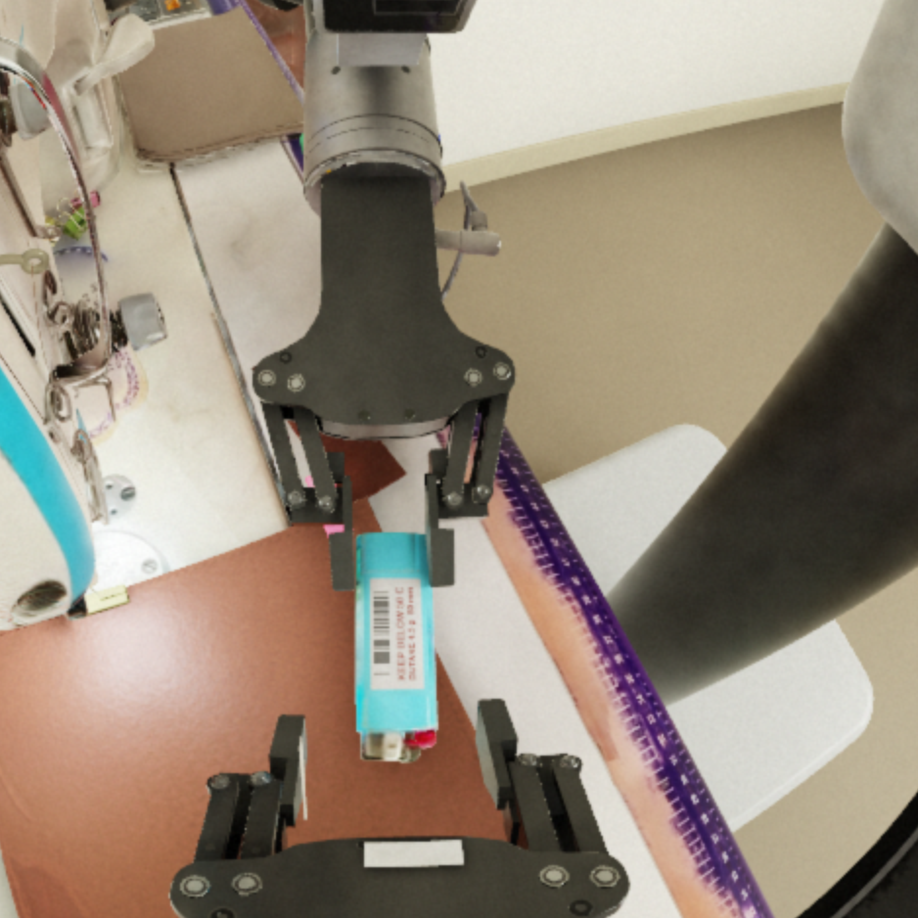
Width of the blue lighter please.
2.5 cm.
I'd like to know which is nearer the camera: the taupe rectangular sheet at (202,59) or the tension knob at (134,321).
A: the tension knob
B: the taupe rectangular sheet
A
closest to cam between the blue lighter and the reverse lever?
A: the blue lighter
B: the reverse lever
A
